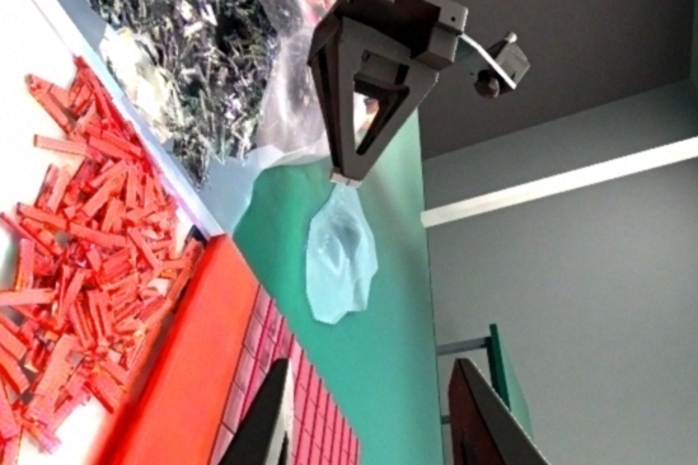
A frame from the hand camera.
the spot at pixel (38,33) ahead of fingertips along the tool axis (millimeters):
238
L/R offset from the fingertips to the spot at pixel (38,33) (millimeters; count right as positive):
-181
